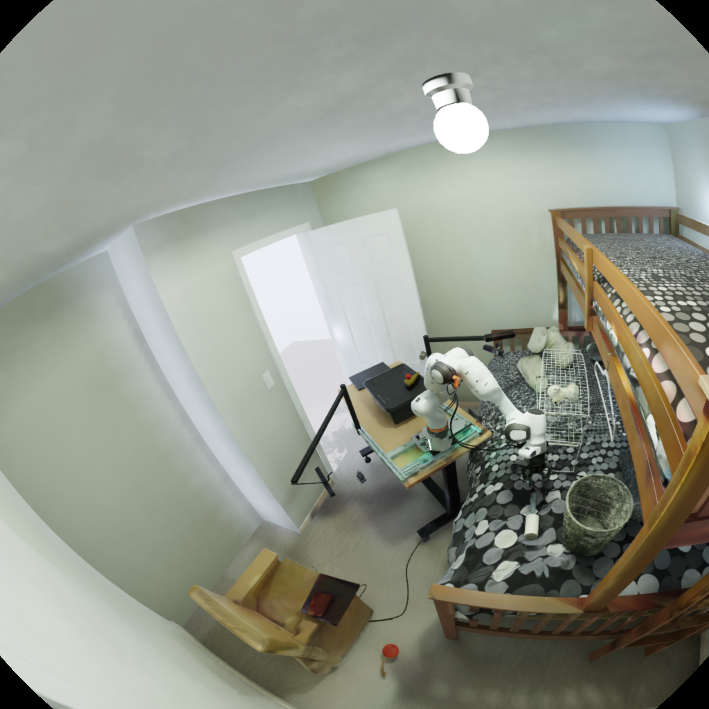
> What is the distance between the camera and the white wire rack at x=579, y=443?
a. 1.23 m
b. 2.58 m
a
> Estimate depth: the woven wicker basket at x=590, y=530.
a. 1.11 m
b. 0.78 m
b
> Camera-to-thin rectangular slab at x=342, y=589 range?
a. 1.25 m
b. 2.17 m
a
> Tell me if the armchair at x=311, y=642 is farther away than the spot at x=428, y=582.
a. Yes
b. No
b
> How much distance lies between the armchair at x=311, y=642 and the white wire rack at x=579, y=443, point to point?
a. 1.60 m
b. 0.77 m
a
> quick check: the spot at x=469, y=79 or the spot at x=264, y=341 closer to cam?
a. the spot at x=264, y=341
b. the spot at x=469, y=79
b
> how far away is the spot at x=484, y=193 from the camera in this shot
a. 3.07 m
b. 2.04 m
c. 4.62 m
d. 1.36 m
b
